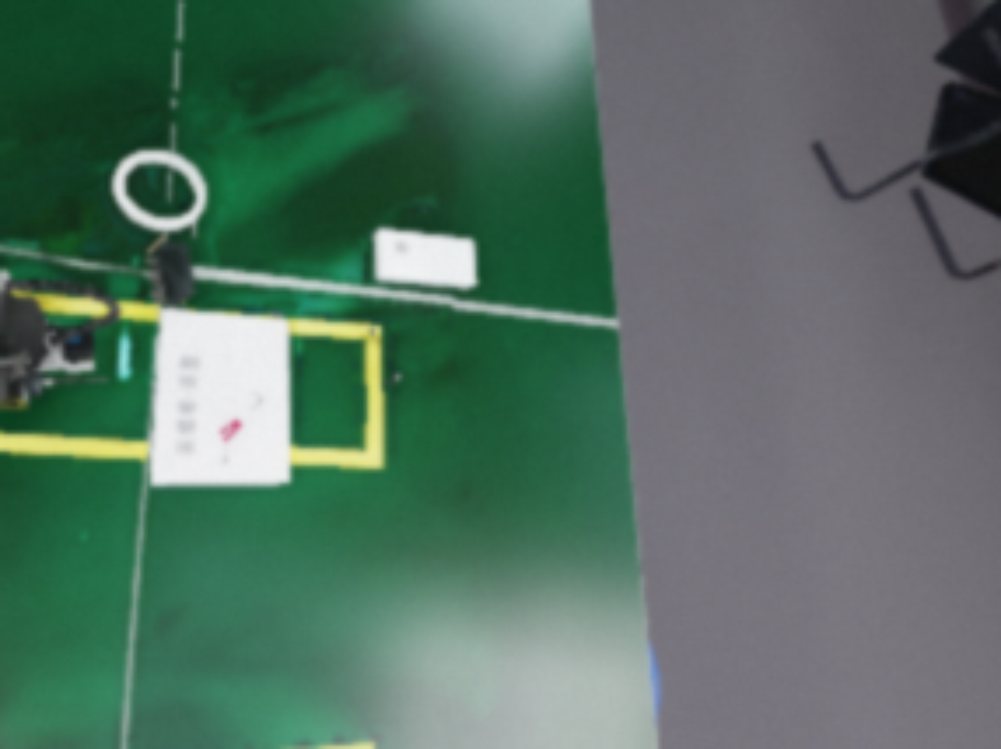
I'm about to grab the white paper sheet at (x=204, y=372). How wide is it in centimeters? Answer in a sentence. The real width of the white paper sheet is about 14.6 cm.
How far off is the white paper sheet from whoever took this picture in centimeters? Answer in a sentence. The distance from the camera to the white paper sheet is 106.7 cm.
Estimate the distance from the camera to the white rectangular slab at (x=404, y=264). Report lengths in centimeters. Answer in a sentence. The estimated depth of the white rectangular slab at (x=404, y=264) from the camera is 120.3 cm.
